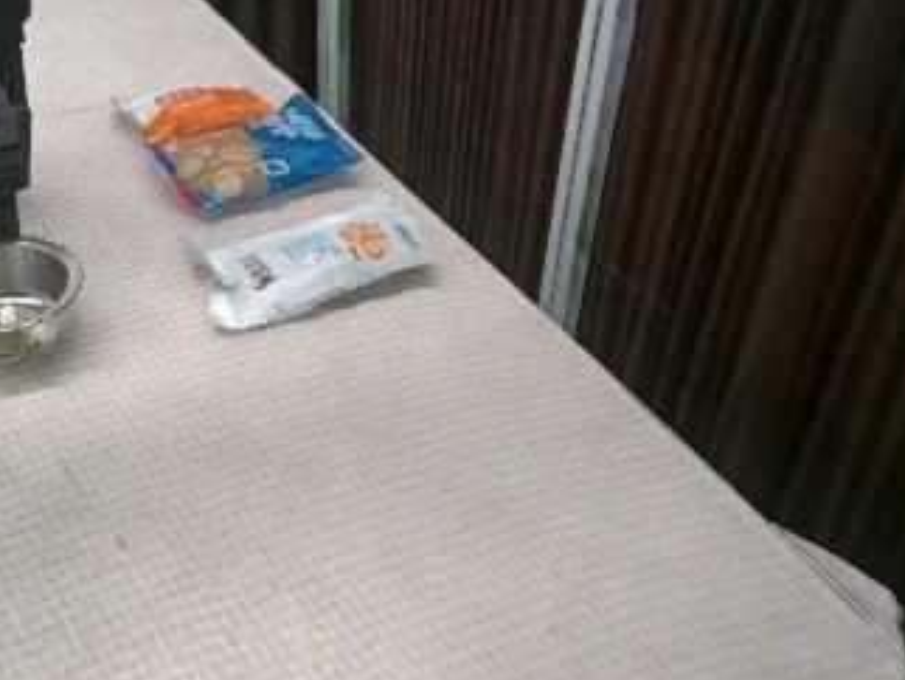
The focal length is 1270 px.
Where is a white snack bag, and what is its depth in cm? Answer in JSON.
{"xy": [276, 268], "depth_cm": 95.3}
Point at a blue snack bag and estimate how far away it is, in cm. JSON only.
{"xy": [212, 164], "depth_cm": 105.8}
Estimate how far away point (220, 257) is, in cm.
98.6
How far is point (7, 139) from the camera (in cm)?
65.2
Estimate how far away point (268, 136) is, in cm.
108.1
